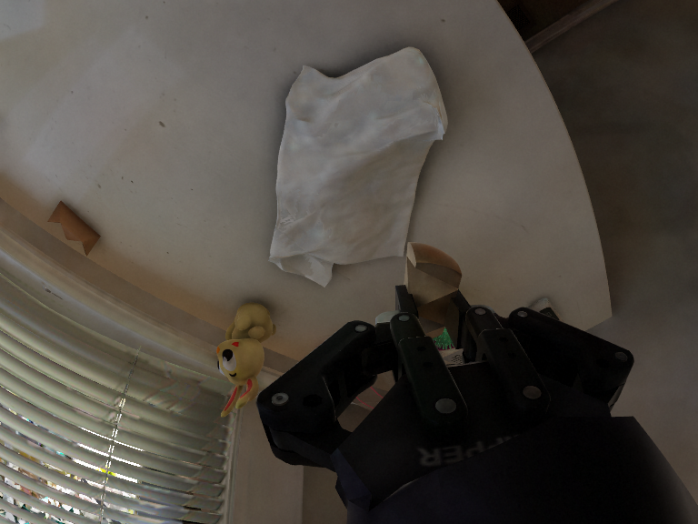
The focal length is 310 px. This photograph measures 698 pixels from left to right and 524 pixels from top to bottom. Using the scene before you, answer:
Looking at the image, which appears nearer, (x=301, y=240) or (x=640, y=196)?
(x=301, y=240)

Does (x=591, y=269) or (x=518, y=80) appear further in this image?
(x=591, y=269)

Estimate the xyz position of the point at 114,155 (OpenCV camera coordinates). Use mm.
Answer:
(-197, -90, 199)

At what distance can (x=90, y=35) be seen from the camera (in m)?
0.122

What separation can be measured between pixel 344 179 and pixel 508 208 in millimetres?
154

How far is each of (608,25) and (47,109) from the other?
1502mm

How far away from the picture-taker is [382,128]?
16.4 centimetres

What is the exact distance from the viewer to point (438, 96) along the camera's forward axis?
5.96 inches

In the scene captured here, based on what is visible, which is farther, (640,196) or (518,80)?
(640,196)

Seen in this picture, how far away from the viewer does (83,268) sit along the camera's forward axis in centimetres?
28.9

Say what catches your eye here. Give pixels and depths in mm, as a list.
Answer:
- white paper towel (364, 153): 176 mm
- light wooden block (420, 279): 152 mm
- yellow bunny toy (240, 341): 304 mm

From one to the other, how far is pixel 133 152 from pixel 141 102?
1.86 inches

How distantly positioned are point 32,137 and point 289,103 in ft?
0.873

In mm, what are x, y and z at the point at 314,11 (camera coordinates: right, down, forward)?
(-20, -144, 138)

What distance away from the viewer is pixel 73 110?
16.1 centimetres

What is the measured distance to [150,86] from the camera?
0.163m

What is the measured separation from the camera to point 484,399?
0.259ft

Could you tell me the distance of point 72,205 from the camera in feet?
0.765
